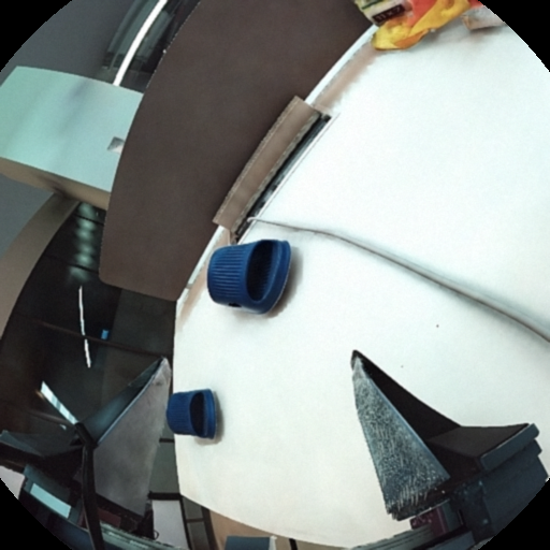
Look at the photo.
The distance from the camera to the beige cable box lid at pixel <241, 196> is 55cm.
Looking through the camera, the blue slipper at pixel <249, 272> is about 40cm away.
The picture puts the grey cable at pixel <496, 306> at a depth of 10cm.
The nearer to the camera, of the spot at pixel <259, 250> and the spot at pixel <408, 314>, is the spot at pixel <408, 314>.
